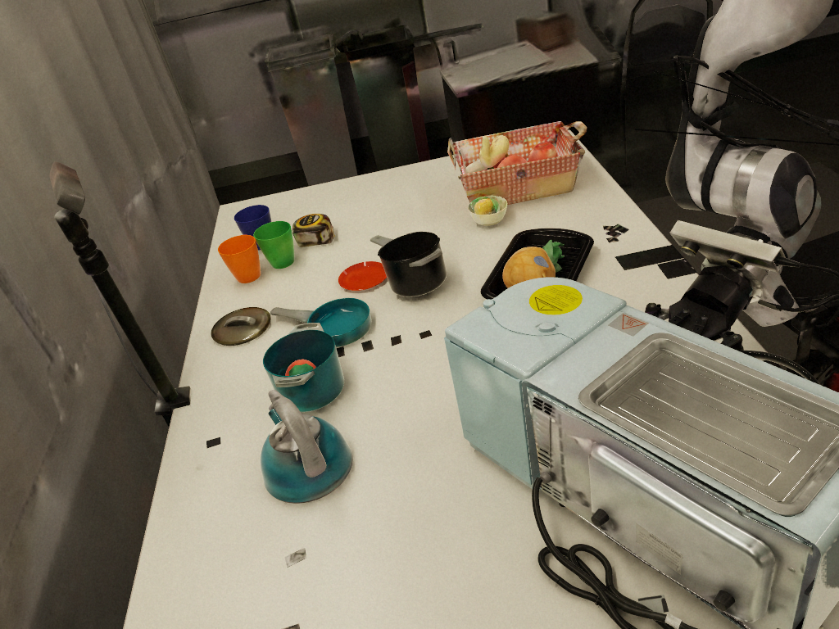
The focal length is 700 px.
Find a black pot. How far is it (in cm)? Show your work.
Position in the image: (410, 260)
Opposite edges: (383, 268), (443, 256)
Size in the image = sqrt((443 - 383)^2 + (268 - 256)^2) = 61 px
Actual size: about 10.9 cm
Distance from the camera = focal length * actual size / size in the image = 700 * 10.9 / 61 = 125.1 cm
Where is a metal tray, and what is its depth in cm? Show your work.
Position in the image: (706, 420)
Opposite edges: (622, 357), (834, 474)
Size in the image = sqrt((834 - 622)^2 + (474 - 357)^2) = 242 px
Actual size: about 22.5 cm
Distance from the camera = focal length * actual size / size in the image = 700 * 22.5 / 242 = 65.1 cm
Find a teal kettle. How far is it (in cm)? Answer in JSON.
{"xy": [332, 454], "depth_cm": 93.8}
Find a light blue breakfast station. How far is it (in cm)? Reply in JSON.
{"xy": [495, 377], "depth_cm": 80.3}
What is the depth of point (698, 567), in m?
0.658
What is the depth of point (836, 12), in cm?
112.9
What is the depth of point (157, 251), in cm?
212.9
